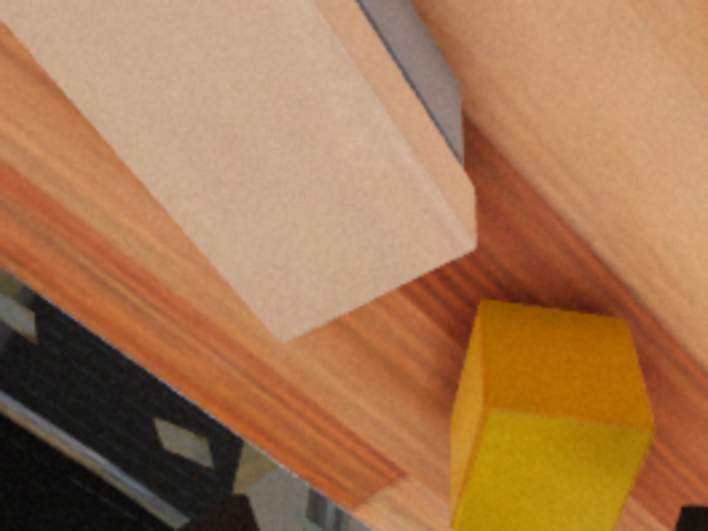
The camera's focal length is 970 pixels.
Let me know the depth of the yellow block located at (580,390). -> 0.153 meters
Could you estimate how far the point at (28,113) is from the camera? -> 0.158 meters
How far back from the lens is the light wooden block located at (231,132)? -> 0.108 meters
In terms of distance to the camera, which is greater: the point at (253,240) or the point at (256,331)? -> the point at (256,331)
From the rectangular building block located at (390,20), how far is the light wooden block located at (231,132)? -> 0.030 meters
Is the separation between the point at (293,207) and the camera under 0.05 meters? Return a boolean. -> false
